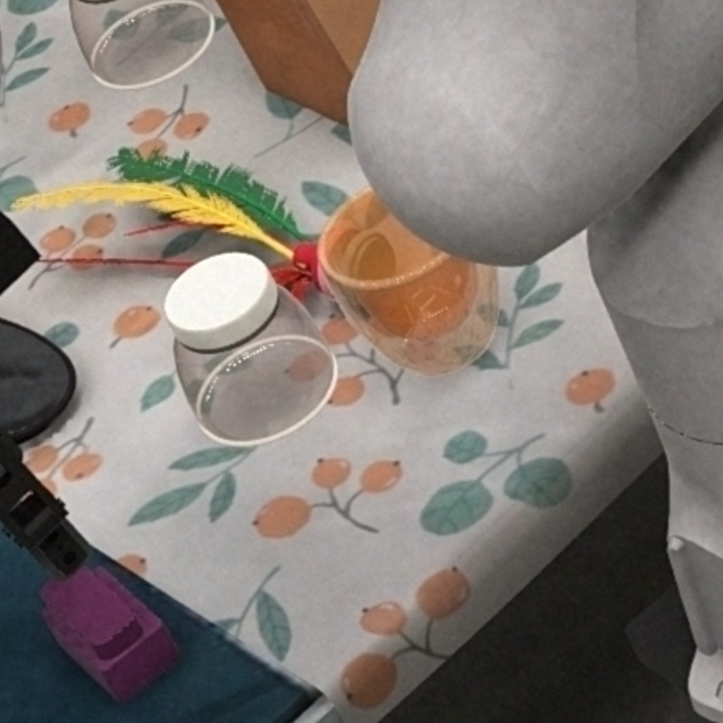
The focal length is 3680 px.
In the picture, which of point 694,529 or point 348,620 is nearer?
point 694,529

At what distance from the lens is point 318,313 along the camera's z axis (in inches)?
72.76

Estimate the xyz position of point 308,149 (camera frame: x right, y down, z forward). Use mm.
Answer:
(-28, -113, 1949)

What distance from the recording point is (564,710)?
2599mm

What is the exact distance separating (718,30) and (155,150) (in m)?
0.67

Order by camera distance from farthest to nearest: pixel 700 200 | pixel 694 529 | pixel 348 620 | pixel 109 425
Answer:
pixel 109 425
pixel 348 620
pixel 694 529
pixel 700 200

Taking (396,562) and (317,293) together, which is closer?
(396,562)

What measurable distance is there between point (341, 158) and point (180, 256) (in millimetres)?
99

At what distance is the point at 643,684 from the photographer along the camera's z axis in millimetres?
2591

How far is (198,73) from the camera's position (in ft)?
6.67

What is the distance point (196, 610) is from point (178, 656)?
30 millimetres

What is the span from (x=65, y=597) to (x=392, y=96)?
482 mm

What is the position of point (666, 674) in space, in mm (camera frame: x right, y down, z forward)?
(132, 135, 1587)

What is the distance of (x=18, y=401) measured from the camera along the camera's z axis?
1852mm

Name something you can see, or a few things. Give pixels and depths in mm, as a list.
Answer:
- purple toy brick (119,646): 1682 mm
- colourful feather toy (236,180): 1909 mm
- jar (274,379): 1768 mm

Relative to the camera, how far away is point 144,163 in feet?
6.34

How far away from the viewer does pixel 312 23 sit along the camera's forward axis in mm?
1889

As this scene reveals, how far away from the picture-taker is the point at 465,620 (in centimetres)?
168.9
